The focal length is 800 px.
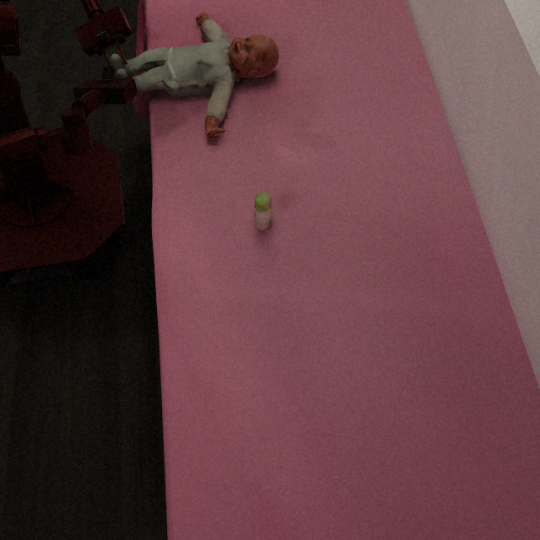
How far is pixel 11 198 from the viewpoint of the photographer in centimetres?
259.9

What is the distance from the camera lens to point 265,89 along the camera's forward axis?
87.29 inches

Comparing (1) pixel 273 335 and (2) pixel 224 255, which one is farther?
(2) pixel 224 255

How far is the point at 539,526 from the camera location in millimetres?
1518

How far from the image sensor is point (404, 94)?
2.205m

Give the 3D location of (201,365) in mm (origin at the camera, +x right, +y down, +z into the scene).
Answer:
(-149, 207, 1718)

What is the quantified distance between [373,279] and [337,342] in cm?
19.2

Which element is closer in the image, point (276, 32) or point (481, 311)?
point (481, 311)

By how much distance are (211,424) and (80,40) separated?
46.81 inches

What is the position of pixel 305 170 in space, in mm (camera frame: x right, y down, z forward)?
(90, -257, 2043)

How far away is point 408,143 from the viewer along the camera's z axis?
209.6cm

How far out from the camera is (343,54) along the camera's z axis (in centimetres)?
230.0

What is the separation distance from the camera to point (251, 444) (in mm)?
1615

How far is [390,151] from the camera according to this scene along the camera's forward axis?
2080 mm

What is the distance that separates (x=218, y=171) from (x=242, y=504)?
0.869 m

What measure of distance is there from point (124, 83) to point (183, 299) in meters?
0.607

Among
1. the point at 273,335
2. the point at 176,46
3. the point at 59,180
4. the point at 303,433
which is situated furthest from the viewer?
the point at 59,180

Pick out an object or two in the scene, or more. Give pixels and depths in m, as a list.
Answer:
- small translucent bottle (263,224): 1.901 m
- baby doll (199,62): 2.177 m
